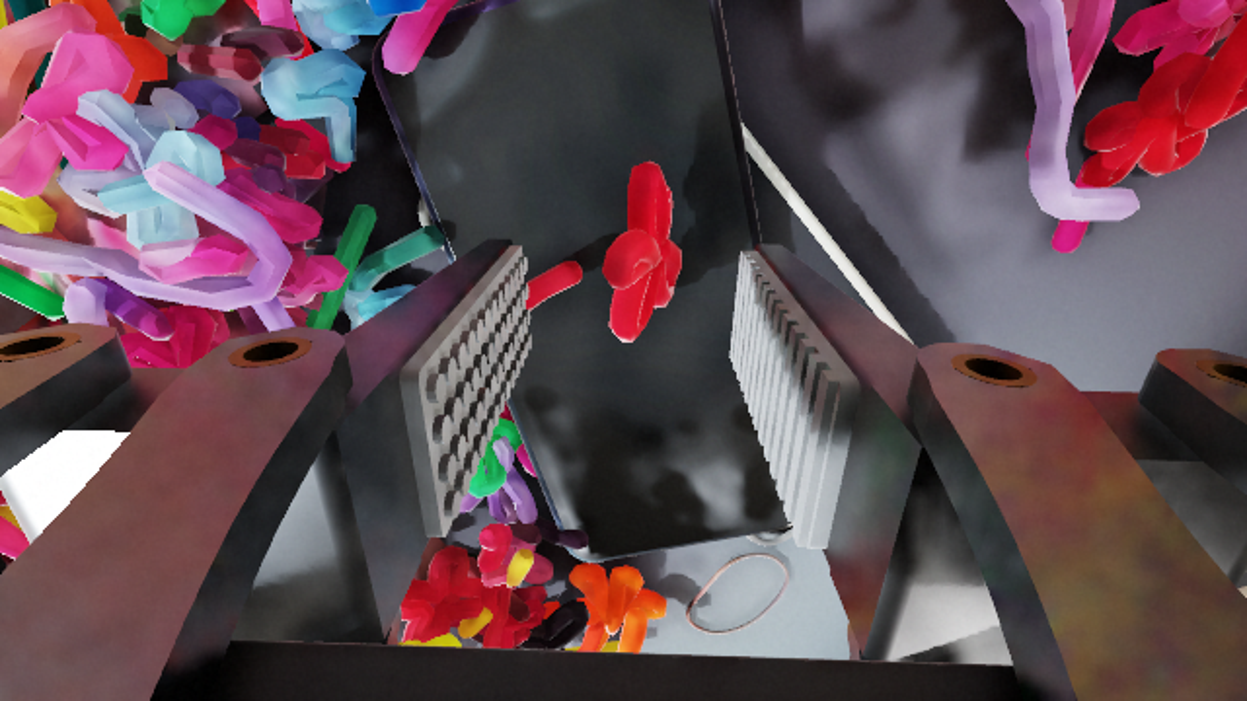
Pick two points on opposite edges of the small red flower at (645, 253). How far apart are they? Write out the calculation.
Physical size ≈ 3.5 cm
Edge pixels: (619, 338), (666, 185)
Size in pixels = sqrt((666 - 619)^2 + (338 - 185)^2) = 160 px
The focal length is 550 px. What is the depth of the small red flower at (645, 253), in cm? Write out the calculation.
Distance from the camera = focal length * physical size / size in pixels = 550 * 3.5 / 160 = 12.0 cm
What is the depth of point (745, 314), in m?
0.097
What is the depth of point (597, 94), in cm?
13.0
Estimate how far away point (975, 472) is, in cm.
3.3
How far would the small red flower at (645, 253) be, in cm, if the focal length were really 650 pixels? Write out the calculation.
Distance from the camera = focal length * physical size / size in pixels = 650 * 3.5 / 160 = 14.2 cm
